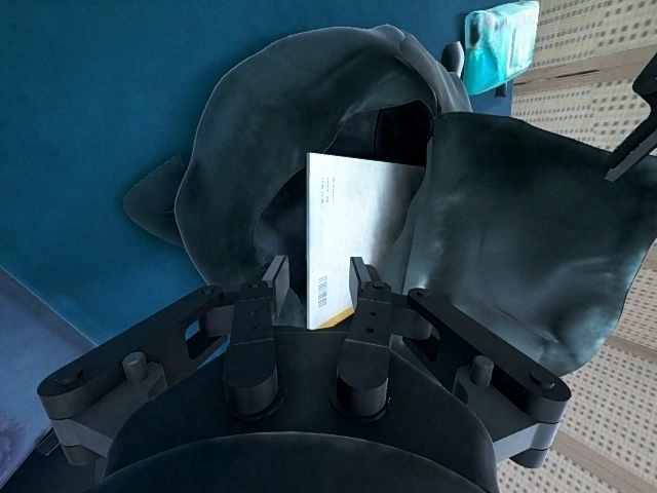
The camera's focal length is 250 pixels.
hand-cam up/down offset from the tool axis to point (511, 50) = Up: 20.8 cm.
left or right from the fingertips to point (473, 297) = Right.
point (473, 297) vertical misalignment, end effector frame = Down: 5.4 cm.
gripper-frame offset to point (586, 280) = Right: 21.3 cm; down: 2.6 cm; forward: 4.2 cm.
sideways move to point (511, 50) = Right: 25.8 cm.
